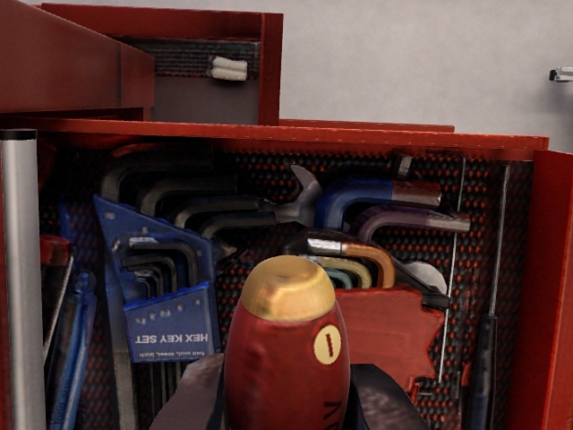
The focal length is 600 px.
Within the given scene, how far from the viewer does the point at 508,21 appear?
1007 mm

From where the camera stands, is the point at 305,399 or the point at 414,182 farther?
the point at 414,182

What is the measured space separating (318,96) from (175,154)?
32.36 inches

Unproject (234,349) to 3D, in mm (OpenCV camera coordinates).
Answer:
(-13, 33, 147)

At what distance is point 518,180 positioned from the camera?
0.240m

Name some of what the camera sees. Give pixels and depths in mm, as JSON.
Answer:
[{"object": "small white block", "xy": [239, 72], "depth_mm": 338}, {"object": "thin bent rod", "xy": [431, 150], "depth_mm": 235}]

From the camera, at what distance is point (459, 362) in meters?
0.253

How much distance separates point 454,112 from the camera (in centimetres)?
103.2

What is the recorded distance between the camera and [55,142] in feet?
0.763

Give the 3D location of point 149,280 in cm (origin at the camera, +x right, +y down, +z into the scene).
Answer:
(-5.2, 2.5, 22.6)

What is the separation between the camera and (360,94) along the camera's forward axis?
1.021 metres

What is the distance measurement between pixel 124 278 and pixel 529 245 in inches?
6.26

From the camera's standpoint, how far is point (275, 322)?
139mm

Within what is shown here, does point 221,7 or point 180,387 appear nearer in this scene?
point 180,387

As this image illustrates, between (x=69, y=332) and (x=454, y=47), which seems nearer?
(x=69, y=332)

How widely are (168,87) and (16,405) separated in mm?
226

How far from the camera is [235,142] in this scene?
23.5 centimetres
